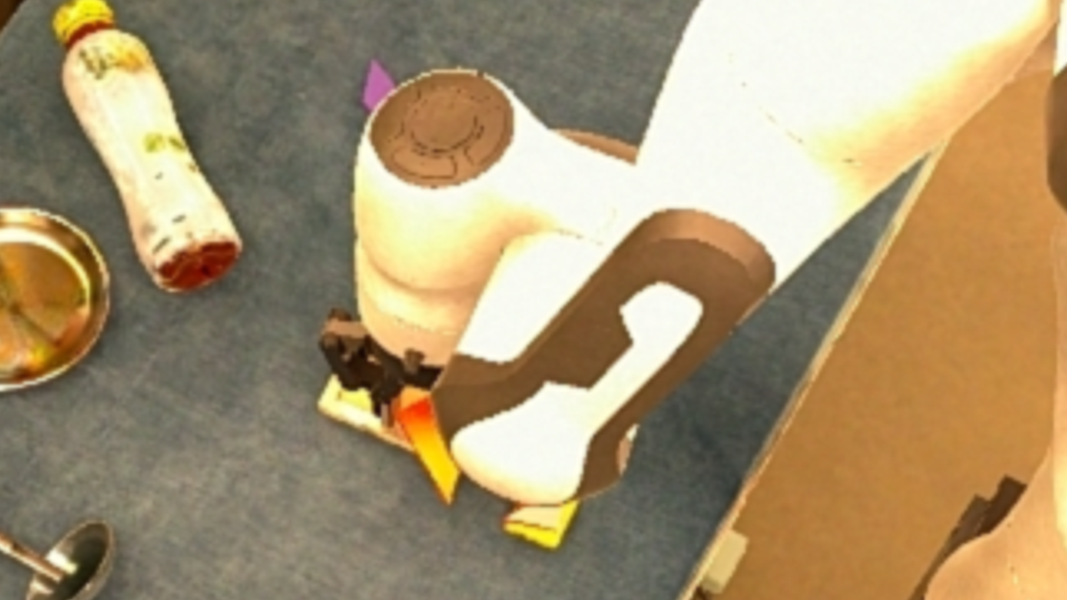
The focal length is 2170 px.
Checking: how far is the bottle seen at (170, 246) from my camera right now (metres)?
1.39 metres
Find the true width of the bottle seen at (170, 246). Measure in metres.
0.05 metres
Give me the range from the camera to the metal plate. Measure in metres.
1.45 metres
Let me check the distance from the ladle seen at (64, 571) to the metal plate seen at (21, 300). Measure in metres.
0.20 metres
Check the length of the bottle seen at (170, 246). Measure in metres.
0.20 metres
